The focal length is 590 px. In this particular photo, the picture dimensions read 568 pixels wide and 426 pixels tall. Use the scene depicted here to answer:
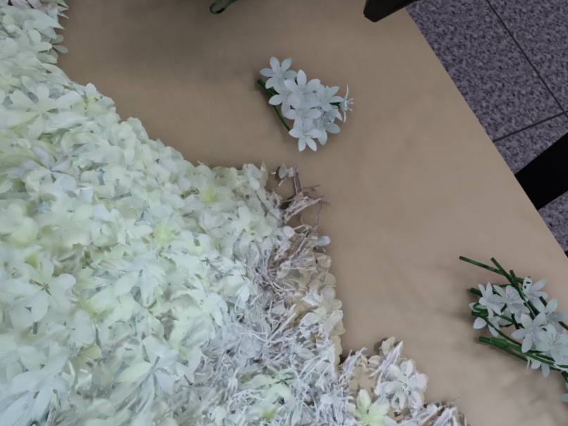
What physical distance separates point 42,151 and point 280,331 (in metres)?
0.174

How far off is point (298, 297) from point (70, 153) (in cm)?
16.3

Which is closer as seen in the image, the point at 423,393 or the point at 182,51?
the point at 423,393

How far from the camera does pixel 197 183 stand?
37.0 centimetres

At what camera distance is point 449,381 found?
387 mm

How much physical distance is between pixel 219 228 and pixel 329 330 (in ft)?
0.316

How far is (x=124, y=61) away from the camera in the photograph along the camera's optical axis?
16.95 inches

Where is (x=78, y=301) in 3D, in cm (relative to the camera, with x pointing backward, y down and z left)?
(-27.7, 4.2, 9.7)

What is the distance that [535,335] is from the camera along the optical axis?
37.6 centimetres

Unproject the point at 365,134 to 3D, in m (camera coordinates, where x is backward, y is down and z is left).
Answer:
(-0.449, -0.059, -0.061)

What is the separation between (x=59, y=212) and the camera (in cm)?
28.8

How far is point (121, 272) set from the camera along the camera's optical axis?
0.297m

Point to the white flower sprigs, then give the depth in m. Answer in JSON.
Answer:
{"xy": [518, 306], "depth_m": 0.376}

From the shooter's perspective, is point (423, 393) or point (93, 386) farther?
point (423, 393)

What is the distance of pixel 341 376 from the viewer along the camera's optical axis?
1.199ft

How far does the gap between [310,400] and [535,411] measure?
15.4 centimetres

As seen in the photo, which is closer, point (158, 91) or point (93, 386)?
point (93, 386)

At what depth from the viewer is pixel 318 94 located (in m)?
0.422
